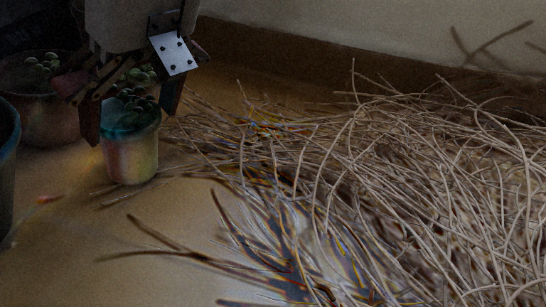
| closest between pixel (93, 290) and the small plant pot at pixel (129, 138) | Pixel (93, 290). |
| closest between pixel (379, 4) and pixel (76, 73) | Pixel (76, 73). |
| closest between pixel (95, 155) and pixel (350, 106) | Pixel (95, 155). |
| closest between pixel (403, 70) and pixel (146, 234) | Pixel (146, 234). |
